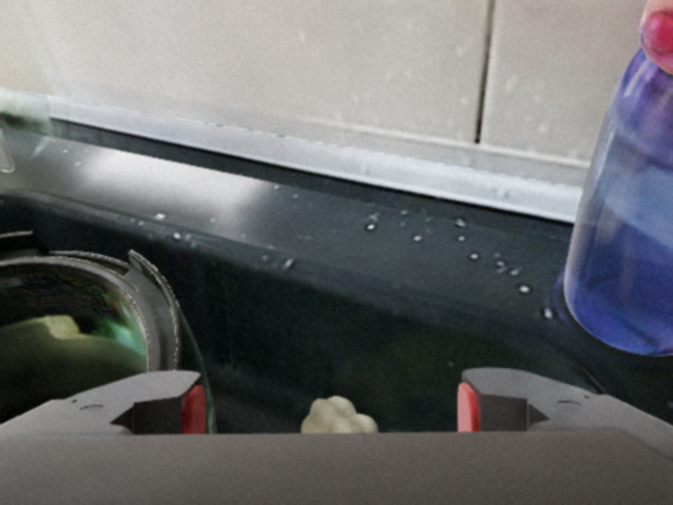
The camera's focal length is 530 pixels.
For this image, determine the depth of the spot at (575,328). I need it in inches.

10.9 in

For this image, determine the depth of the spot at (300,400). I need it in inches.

14.8 in

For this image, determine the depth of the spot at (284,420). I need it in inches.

14.7 in

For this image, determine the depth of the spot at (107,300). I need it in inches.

13.7 in

